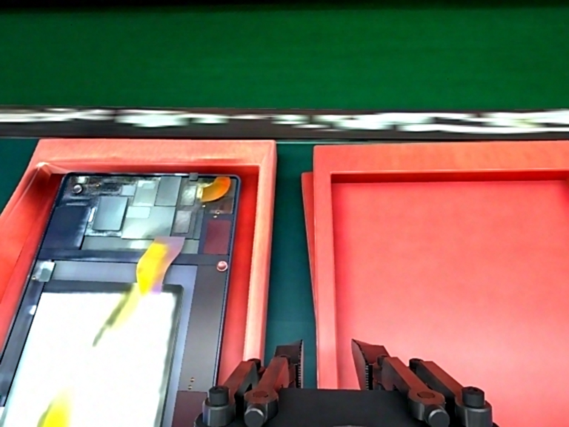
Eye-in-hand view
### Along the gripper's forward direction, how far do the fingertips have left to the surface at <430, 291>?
4 cm.

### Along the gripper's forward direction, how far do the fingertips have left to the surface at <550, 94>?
18 cm.

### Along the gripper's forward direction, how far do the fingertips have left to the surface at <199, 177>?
11 cm.

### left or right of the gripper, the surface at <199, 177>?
Left.

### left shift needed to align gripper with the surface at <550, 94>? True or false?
False.

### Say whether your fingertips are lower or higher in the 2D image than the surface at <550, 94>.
Lower.

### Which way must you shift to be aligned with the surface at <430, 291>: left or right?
Right.

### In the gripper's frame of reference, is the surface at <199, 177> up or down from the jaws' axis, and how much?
Up: 12 cm.

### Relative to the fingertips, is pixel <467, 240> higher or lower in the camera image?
Higher.

